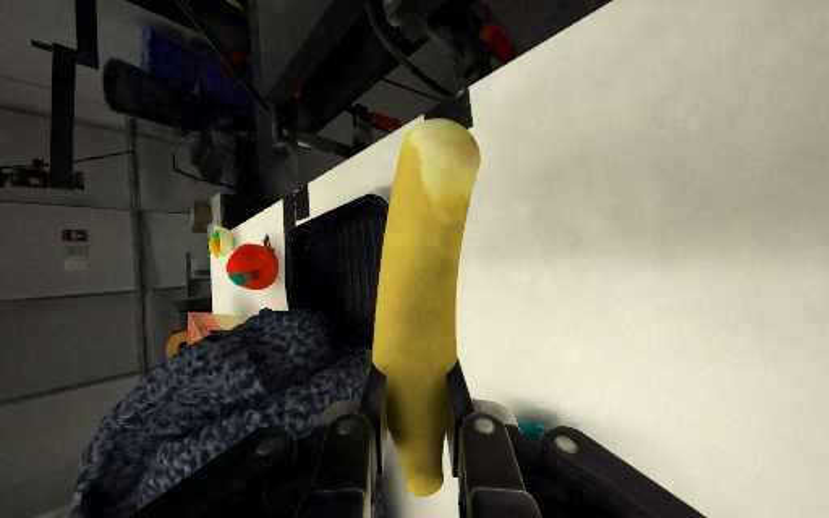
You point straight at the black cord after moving 1.0 cm to the left and 20.4 cm up.
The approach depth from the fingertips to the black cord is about 17.5 cm.
